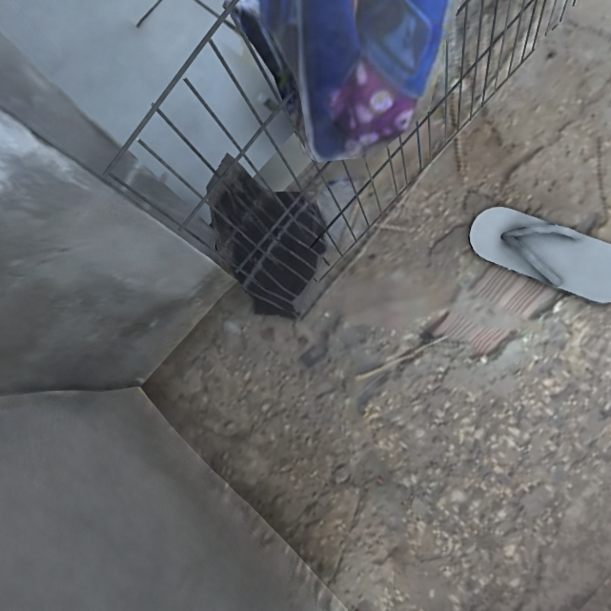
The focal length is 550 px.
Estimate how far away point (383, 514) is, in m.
0.858
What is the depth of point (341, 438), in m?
0.887
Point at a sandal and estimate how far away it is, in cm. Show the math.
Pixel: (605, 271)
Endpoints: (541, 282), (563, 227)
Size in the image = sqrt((563 - 541)^2 + (282 - 227)^2) = 59 px
Actual size ≈ 9.0 cm
Depth = focal length * actual size / size in the image = 550 * 9.0 / 59 = 83.9 cm
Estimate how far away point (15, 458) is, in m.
0.537
